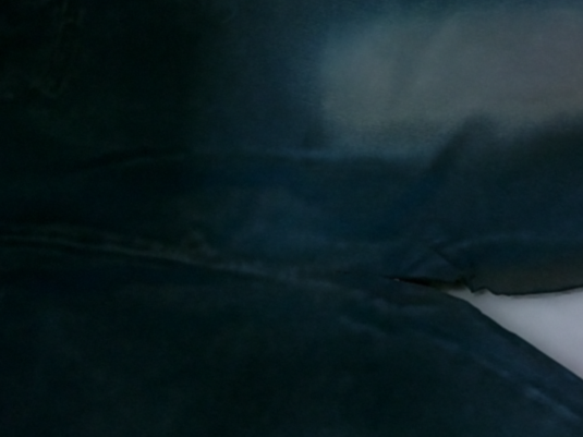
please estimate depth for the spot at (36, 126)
488 millimetres
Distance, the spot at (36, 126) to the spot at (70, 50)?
49 millimetres
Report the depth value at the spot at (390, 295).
433 millimetres
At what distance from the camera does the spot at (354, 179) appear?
459 millimetres
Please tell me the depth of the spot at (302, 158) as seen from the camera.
469 millimetres
